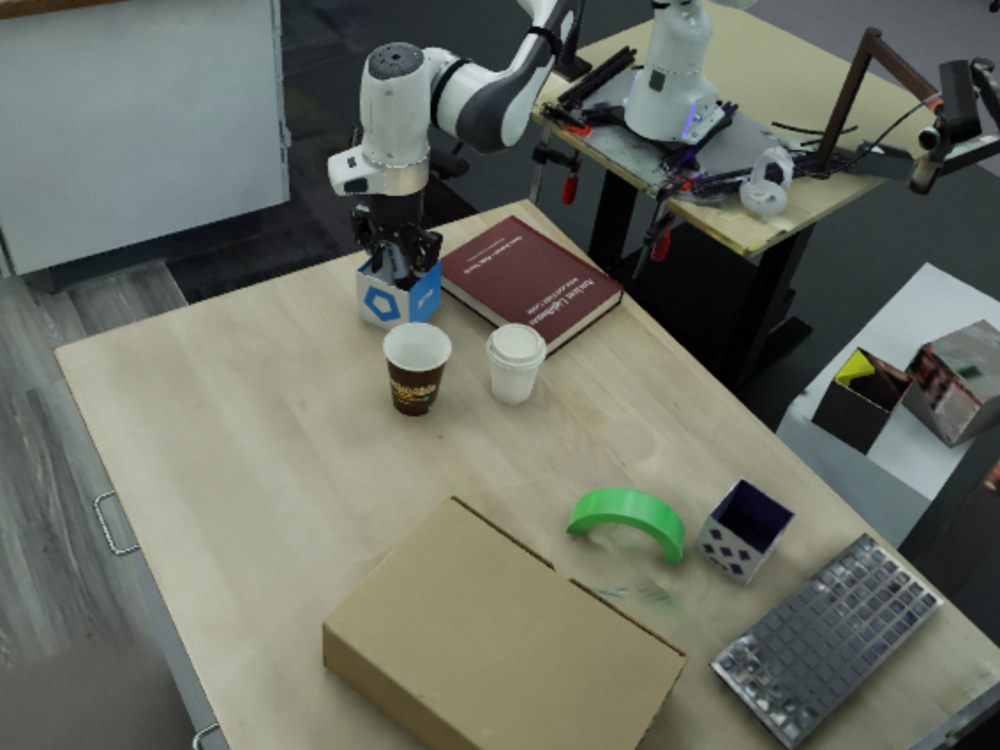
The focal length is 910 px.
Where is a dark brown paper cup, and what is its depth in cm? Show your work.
Pixel: (422, 355)
Edge pixels: (417, 323), (417, 416)
Apparent span = 416 − 323 = 93 px
Real span ≈ 12.7 cm
Depth = focal length × real span / apparent span = 910 × 12.7 / 93 = 124.3 cm
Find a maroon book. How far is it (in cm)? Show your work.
Pixel: (549, 292)
Edge pixels: (467, 243), (588, 327)
Apparent span = √((588 − 467)² + (327 − 243)²) = 147 px
Real span ≈ 24.4 cm
Depth = focal length × real span / apparent span = 910 × 24.4 / 147 = 151.0 cm
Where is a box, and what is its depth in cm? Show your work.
Pixel: (849, 415)
Edge pixels: (837, 437), (884, 361)
Apparent span = √((884 − 837)² + (437 − 361)²) = 89 px
Real span ≈ 16.3 cm
Depth = focal length × real span / apparent span = 910 × 16.3 / 89 = 166.7 cm
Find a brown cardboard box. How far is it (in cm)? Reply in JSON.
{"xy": [510, 726], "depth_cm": 86.9}
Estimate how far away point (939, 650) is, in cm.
107.5
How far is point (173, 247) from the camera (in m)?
2.67
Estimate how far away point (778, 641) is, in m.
1.04
